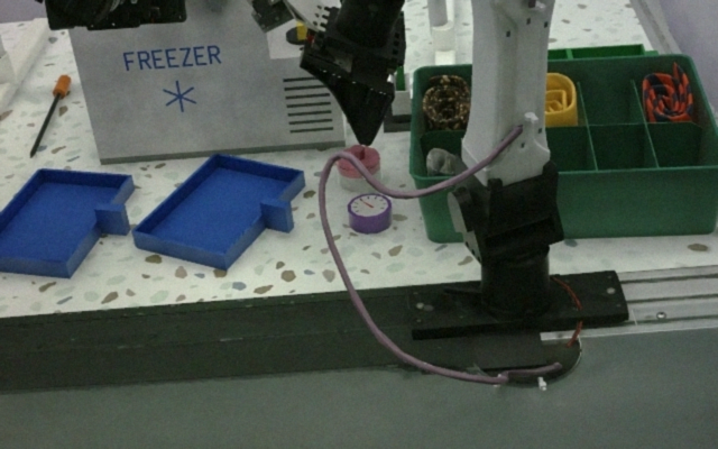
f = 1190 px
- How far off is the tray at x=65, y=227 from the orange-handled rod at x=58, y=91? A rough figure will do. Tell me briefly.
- It's about 31 centimetres.
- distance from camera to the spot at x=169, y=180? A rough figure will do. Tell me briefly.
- Close to 135 centimetres.
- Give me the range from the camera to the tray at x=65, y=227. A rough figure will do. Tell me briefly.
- About 129 centimetres.
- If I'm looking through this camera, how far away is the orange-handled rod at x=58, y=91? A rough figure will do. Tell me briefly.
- The depth is 153 centimetres.
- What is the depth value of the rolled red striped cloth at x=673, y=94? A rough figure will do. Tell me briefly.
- Depth: 129 centimetres.
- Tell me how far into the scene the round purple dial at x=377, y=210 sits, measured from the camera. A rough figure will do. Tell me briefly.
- It's about 123 centimetres away.
